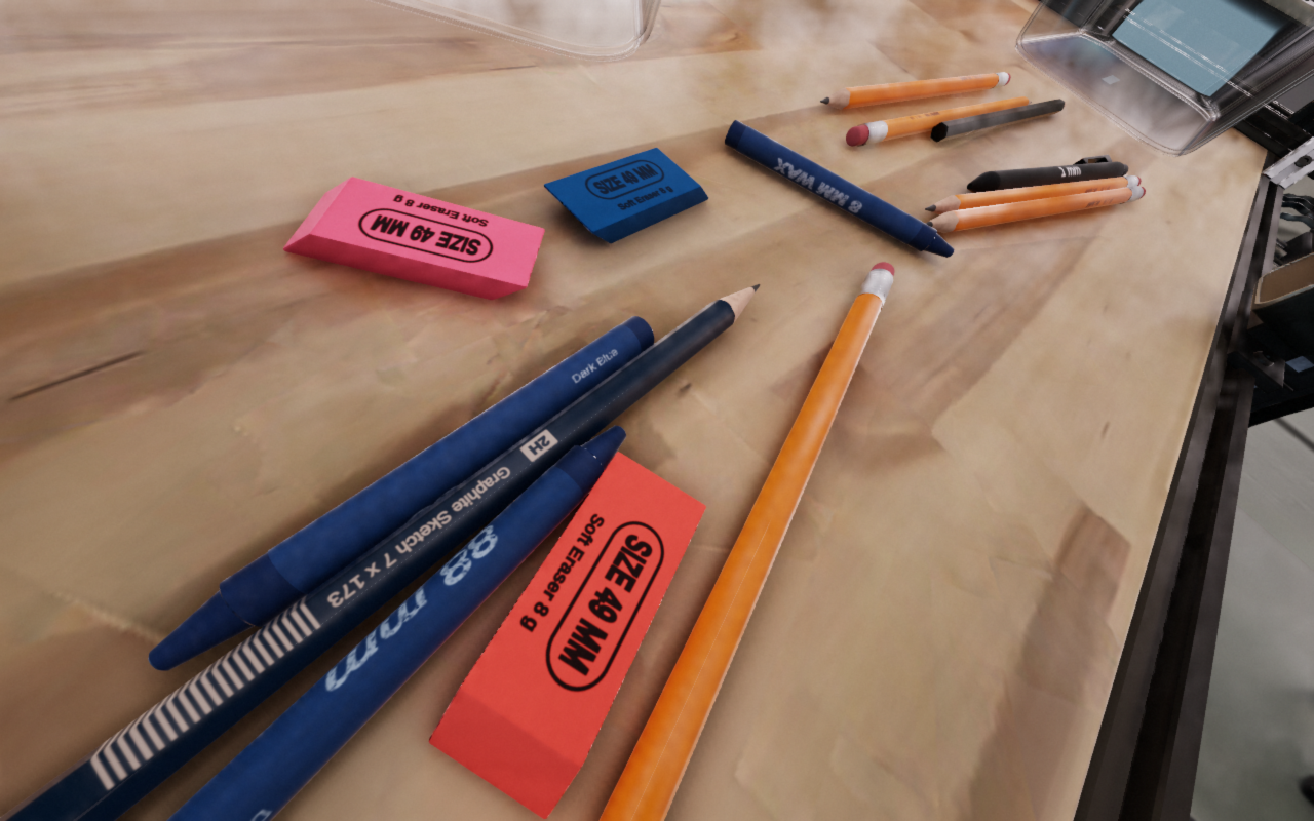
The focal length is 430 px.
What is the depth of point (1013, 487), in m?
0.112
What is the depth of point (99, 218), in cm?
8.3
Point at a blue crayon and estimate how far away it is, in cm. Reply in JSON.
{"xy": [267, 596], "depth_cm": 5.6}
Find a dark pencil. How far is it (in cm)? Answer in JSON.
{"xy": [171, 721], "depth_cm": 4.9}
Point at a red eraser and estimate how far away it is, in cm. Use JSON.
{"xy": [617, 540], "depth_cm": 7.2}
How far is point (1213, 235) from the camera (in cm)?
24.8
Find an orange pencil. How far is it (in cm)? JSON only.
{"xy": [655, 773], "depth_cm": 5.8}
